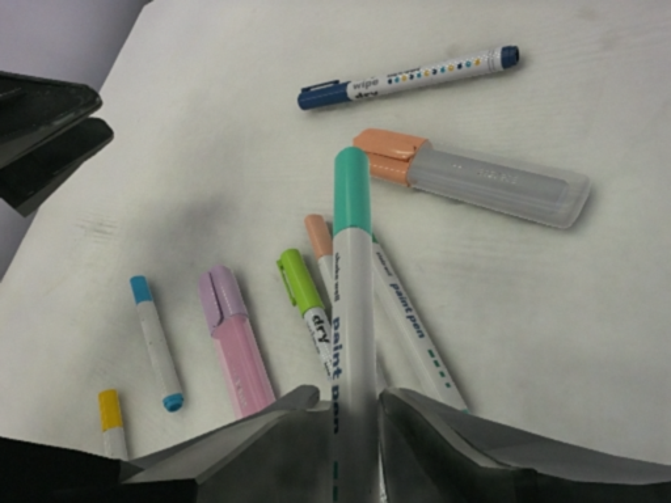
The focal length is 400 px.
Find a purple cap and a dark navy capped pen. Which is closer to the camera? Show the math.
Purple cap: at (226, 296), depth ≈ 24.4 cm
Dark navy capped pen: at (448, 74), depth ≈ 21.9 cm
Depths: 21.9 < 24.4
Answer: dark navy capped pen
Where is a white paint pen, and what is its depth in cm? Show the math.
Pixel: (413, 330)
Edge pixels: (399, 339), (423, 326)
Size in pixels = √((423 - 399)² + (339 - 326)²) = 27 px
Physical size ≈ 1.2 cm
Distance from the camera = focal length · physical size / size in pixels = 400 · 1.2 / 27 = 17.8 cm
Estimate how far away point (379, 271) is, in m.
0.192
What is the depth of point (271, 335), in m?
0.233
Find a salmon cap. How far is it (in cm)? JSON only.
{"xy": [317, 224], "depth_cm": 23.0}
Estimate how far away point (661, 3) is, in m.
0.176
